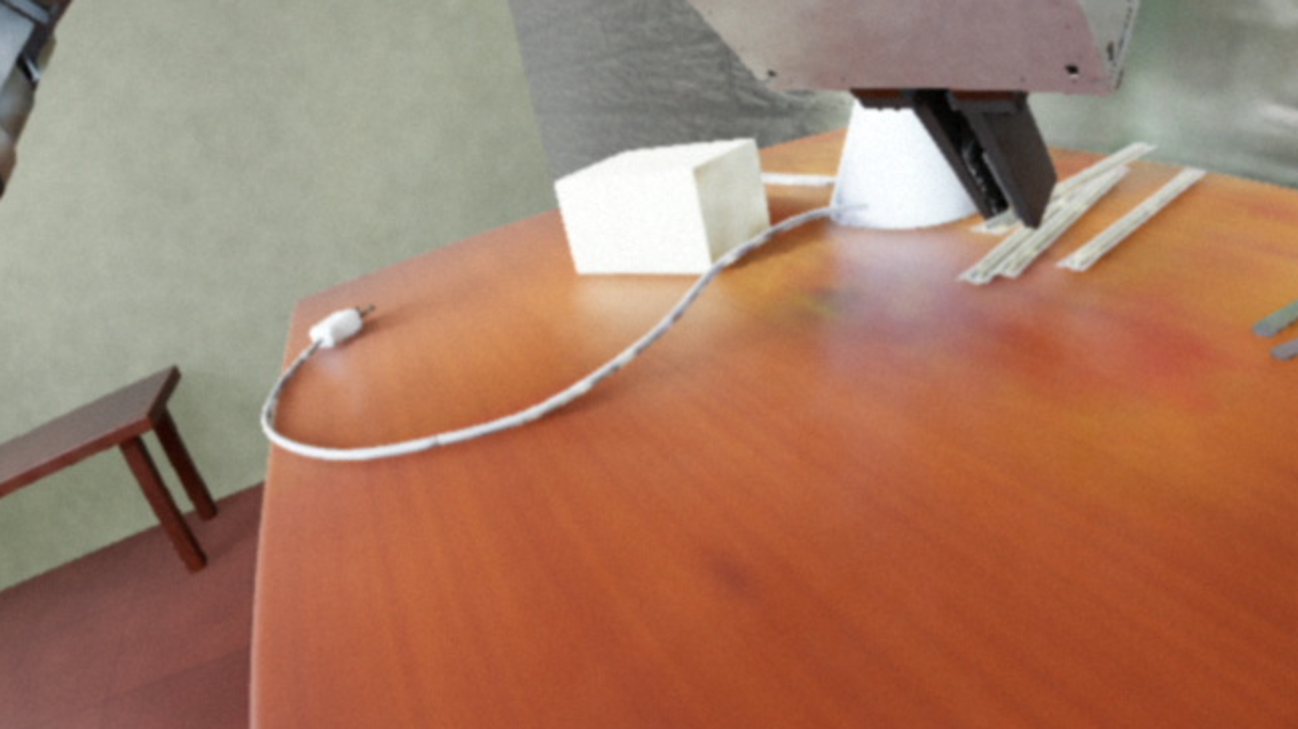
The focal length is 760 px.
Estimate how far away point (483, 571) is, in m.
0.212
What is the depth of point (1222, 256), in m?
0.308
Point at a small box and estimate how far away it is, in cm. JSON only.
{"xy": [700, 203], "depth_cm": 39.4}
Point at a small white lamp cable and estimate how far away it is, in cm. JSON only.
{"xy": [326, 334], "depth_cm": 43.4}
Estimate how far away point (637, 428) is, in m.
0.273
